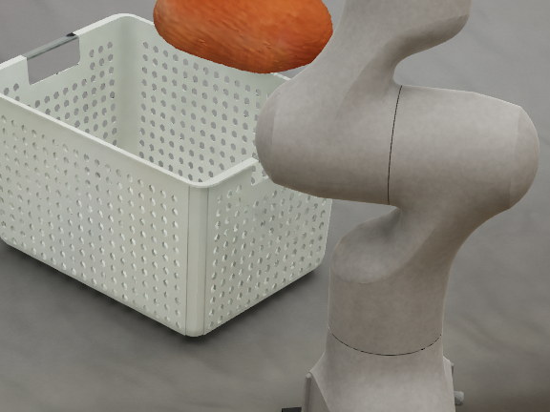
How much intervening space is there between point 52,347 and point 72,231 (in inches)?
5.33

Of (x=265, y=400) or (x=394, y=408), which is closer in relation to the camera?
(x=394, y=408)

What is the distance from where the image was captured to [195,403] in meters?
2.171

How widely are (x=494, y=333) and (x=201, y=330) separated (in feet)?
1.038

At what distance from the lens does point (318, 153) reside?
1.901 meters

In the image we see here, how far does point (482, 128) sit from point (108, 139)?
73.7 centimetres

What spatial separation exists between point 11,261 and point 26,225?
0.193ft

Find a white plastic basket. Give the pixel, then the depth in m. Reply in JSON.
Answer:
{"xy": [196, 257], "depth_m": 2.192}

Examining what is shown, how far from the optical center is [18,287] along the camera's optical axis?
2.352m

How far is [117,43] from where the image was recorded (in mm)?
2480

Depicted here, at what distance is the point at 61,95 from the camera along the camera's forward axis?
243.3 cm

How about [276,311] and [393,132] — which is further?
[276,311]

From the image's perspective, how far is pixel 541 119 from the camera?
2738 millimetres

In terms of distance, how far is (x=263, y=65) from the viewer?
2151 mm

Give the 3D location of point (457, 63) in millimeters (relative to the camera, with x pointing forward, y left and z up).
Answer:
(2871, -245, 191)

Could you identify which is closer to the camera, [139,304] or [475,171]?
[475,171]

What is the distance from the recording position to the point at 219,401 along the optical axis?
2.177 meters

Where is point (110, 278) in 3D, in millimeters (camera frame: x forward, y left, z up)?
(2297, 177, -77)
